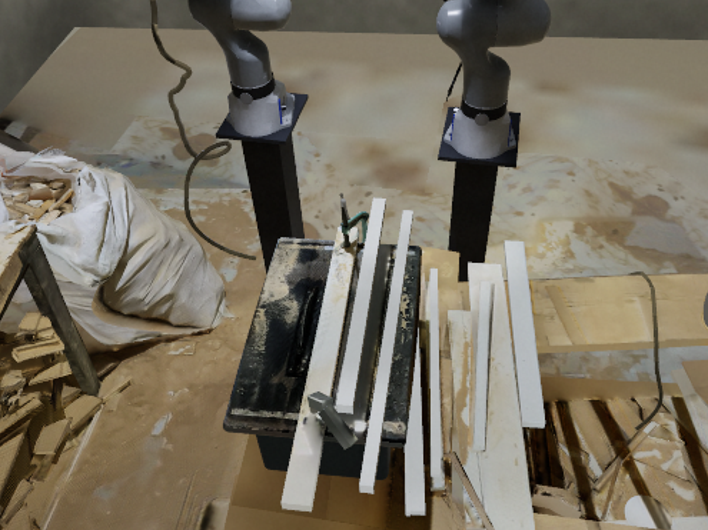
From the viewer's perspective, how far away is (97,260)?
199.6cm

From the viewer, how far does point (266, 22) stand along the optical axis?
159.5 centimetres

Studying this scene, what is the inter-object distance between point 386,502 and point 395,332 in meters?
0.34

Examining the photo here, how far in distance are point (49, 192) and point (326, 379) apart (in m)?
1.32

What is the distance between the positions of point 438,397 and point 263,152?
2.924 ft

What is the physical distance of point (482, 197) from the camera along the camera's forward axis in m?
1.88

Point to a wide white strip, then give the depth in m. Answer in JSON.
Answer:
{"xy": [515, 250], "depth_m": 1.793}

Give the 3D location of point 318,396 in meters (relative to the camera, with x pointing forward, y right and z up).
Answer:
(1.172, -0.062, -0.229)

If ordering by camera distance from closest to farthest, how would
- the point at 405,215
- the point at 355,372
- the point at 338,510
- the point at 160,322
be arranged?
the point at 355,372 < the point at 338,510 < the point at 405,215 < the point at 160,322

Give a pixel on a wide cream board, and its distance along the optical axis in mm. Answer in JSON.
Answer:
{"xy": [511, 482], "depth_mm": 1347}

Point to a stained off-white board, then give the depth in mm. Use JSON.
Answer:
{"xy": [465, 386], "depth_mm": 1513}

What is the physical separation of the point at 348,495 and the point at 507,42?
40.90 inches

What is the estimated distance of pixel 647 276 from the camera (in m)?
1.70

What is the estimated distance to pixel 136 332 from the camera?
241.5cm

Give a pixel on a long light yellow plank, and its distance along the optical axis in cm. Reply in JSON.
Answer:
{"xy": [602, 306], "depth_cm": 166.9}

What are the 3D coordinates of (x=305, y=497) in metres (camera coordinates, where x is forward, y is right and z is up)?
(1.092, -0.079, -0.377)

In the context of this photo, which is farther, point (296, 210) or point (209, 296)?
point (209, 296)

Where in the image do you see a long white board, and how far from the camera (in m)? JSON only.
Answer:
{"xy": [309, 456], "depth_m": 1.143}

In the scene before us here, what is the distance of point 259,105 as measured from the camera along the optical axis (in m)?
1.77

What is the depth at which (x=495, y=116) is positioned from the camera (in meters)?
1.65

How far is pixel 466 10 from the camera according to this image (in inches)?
58.17

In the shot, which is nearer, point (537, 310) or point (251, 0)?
point (251, 0)
